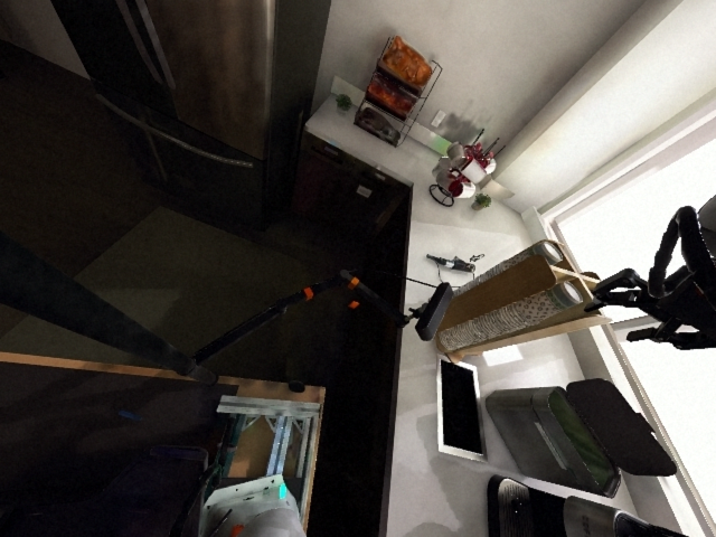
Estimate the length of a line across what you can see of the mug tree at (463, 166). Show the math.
Real size ≈ 25.8 cm
Edges: (446, 151), (480, 180)
Size in the image = √((480 - 446)² + (180 - 151)²) = 45 px
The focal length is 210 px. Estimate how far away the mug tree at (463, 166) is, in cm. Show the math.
Depth = focal length × real size / size in the image = 210 × 25.8 / 45 = 120.4 cm
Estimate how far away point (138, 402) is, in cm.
53.8
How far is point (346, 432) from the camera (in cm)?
95.2
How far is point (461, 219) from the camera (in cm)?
139.9
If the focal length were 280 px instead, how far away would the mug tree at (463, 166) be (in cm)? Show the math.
Depth = focal length × real size / size in the image = 280 × 25.8 / 45 = 160.5 cm
